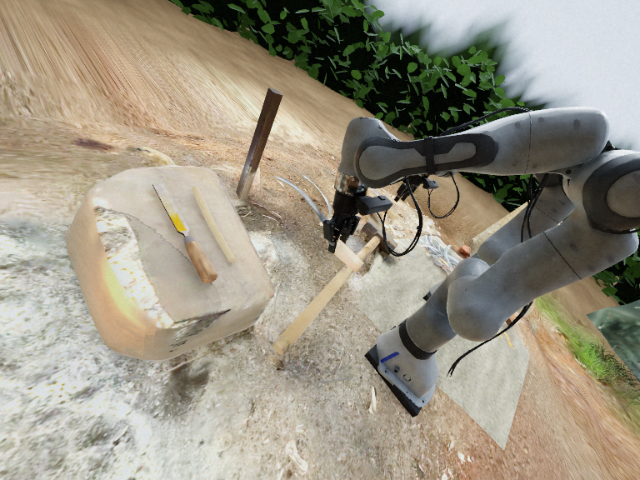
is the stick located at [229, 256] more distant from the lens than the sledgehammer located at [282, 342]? Nope
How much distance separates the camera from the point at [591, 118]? 337 millimetres
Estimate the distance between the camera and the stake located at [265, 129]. 840 millimetres
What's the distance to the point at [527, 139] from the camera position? 377 millimetres
